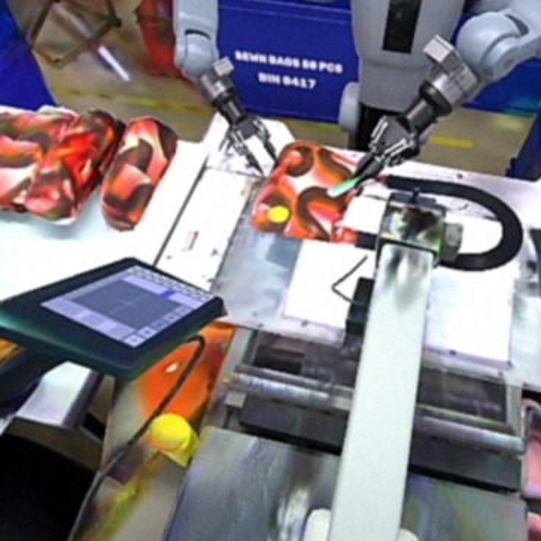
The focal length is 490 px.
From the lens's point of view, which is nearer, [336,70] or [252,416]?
[252,416]

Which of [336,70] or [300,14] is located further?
[336,70]

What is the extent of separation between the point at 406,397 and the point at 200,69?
856mm

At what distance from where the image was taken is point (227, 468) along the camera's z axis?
855mm

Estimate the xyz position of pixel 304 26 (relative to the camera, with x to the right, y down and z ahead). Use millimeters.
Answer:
(162, -1106, 2278)

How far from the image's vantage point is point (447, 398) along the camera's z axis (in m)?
0.951

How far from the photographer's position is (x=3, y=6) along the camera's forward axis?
1904 millimetres

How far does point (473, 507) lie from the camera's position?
0.791 m

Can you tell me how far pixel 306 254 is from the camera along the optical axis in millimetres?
1159

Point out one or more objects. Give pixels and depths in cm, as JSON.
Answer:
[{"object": "control screen", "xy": [76, 325], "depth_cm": 81.0}]

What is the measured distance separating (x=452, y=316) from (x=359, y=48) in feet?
2.300

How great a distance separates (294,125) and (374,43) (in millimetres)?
1541

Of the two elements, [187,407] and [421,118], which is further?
[187,407]

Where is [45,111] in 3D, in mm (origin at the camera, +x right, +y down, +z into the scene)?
(-564, -400, 1307)

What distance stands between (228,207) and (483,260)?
63.2cm

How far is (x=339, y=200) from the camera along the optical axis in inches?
47.94

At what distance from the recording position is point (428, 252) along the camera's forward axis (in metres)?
0.850

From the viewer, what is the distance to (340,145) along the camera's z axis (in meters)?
2.614
